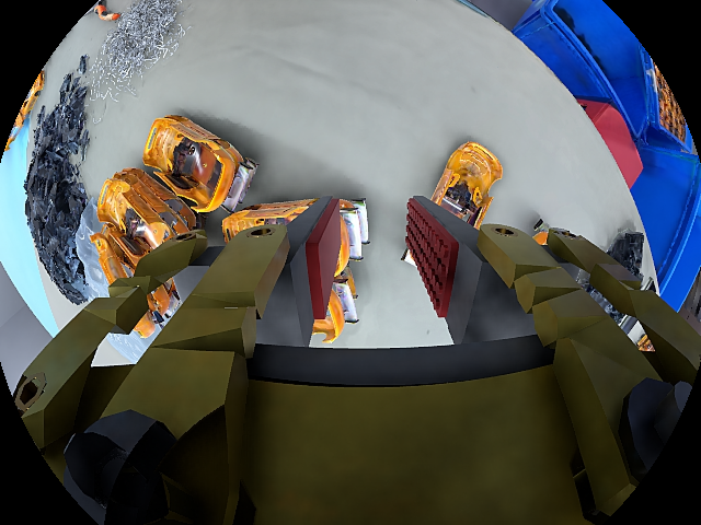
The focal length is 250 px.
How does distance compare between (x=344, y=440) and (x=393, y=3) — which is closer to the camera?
(x=344, y=440)

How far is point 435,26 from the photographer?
156 mm

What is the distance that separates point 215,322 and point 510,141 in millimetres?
287

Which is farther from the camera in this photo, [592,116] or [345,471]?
[592,116]

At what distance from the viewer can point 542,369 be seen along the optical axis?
0.73 inches

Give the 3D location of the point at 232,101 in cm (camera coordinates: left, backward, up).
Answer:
(11.7, -19.5, 16.1)

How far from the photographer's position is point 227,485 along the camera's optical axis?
0.035ft

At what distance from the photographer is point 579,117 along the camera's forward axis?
175 mm

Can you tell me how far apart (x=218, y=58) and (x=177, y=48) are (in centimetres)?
6.7

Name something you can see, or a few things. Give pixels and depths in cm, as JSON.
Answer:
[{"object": "orange toy car shell", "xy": [169, 148], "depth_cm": 19.0}]

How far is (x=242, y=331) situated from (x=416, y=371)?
0.055 ft

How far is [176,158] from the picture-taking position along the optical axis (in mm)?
177

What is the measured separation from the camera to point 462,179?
0.219 meters

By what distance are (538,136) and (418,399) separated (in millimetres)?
305

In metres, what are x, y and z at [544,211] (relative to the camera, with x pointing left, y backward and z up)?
(-0.230, -0.231, 0.060)

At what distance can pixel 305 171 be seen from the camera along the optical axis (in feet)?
0.745

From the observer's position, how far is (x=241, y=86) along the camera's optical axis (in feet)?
0.619

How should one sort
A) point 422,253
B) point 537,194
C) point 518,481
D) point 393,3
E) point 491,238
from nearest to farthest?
point 518,481
point 491,238
point 422,253
point 393,3
point 537,194
